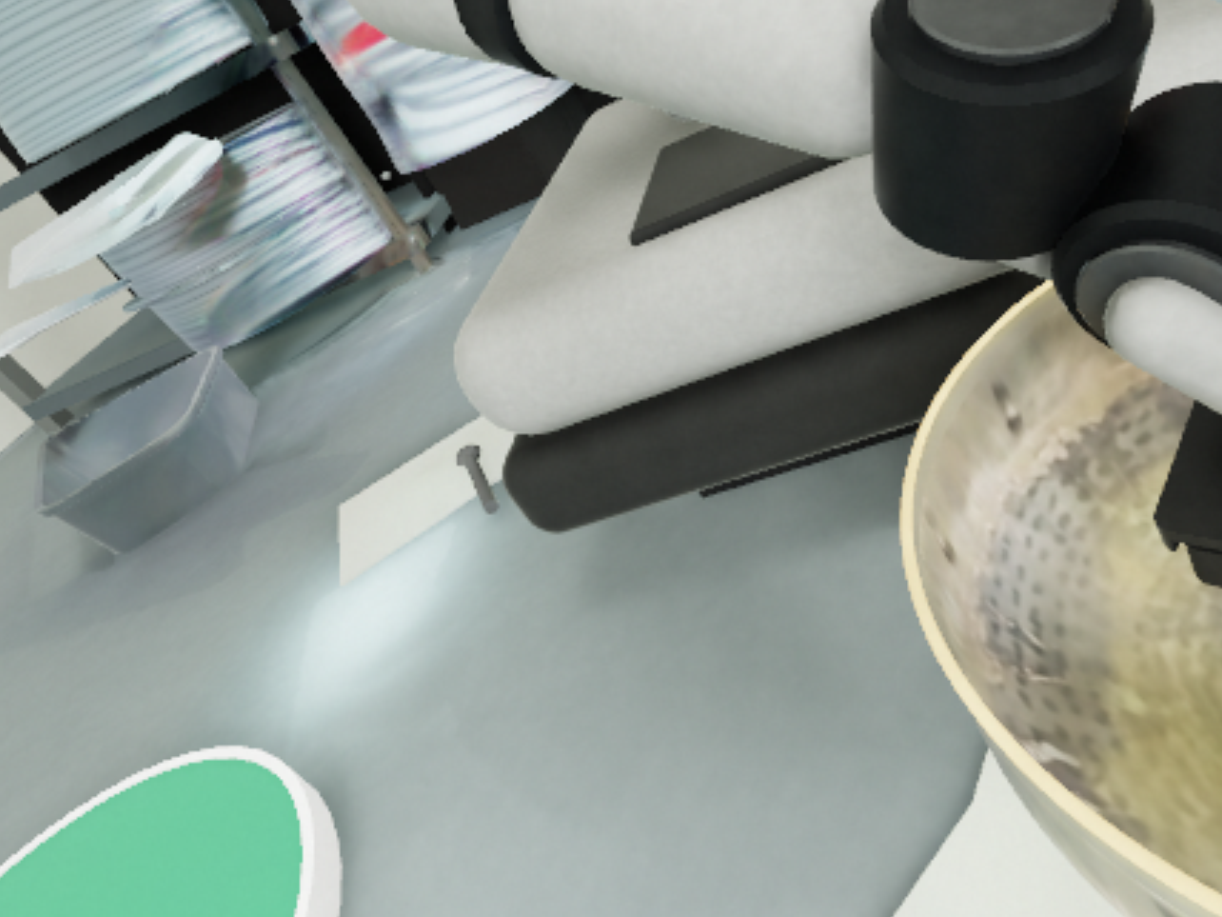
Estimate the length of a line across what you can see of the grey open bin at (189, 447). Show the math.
Real span ≈ 29.7 cm
Edges: (56, 516), (248, 389)
Apparent span = √((248 - 56)² + (516 - 389)²) = 230 px
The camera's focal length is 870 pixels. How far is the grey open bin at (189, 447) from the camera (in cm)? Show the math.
Depth = focal length · real span / apparent span = 870 · 29.7 / 230 = 112.3 cm
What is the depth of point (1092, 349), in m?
0.414
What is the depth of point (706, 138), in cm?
57.4
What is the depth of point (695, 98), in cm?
25.0
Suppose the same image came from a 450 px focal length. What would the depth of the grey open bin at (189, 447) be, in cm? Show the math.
Depth = focal length · real span / apparent span = 450 · 29.7 / 230 = 58.1 cm
